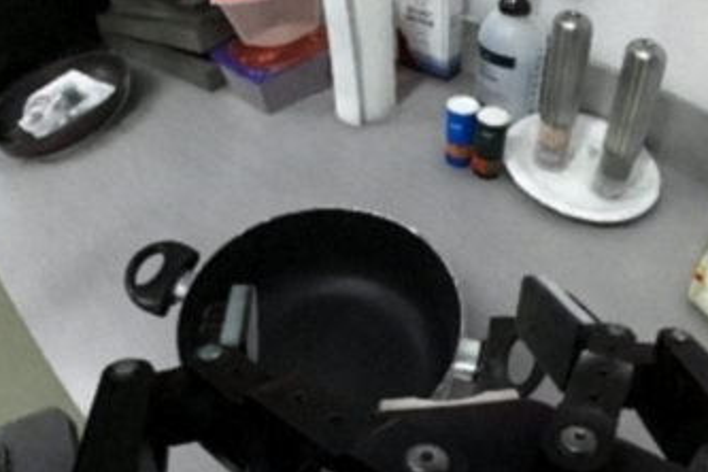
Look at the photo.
What is the full left/right, up/down, forward/back move of the jaws toward pixel (598,307)?
Answer:
30.6 cm right, 16.0 cm down, 28.3 cm forward
How far apart are the fingertips and pixel (309,266)?
Answer:
39.4 cm
